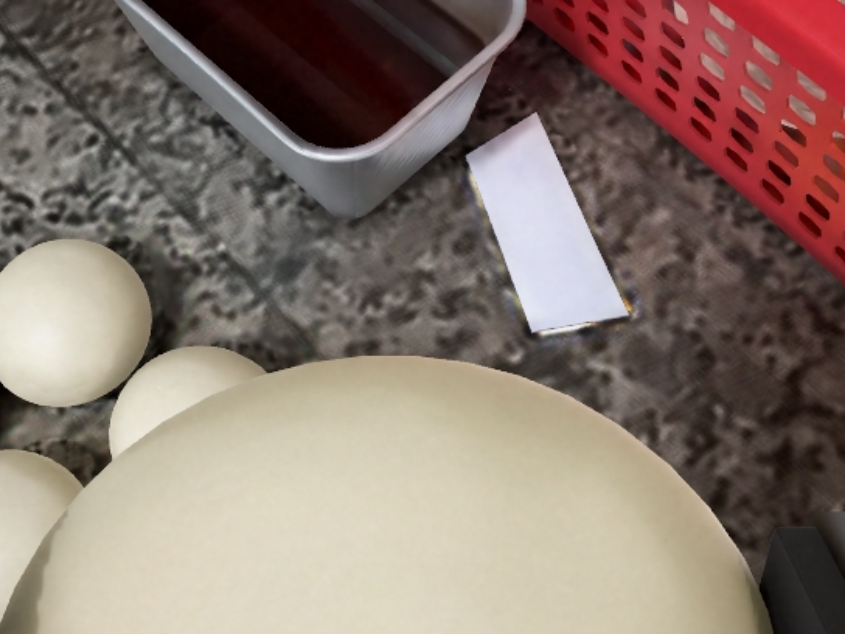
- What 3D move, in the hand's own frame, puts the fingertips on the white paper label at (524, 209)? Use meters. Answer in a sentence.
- It's 0.051 m to the right, 0.081 m down and 0.267 m forward.
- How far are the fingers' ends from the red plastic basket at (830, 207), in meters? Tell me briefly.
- My estimate: 0.268 m.
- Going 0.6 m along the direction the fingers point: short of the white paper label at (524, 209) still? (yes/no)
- No.
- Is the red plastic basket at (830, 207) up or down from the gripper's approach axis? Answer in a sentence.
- For pointing at the red plastic basket at (830, 207), the required vertical shift in the end effector's frame is down.
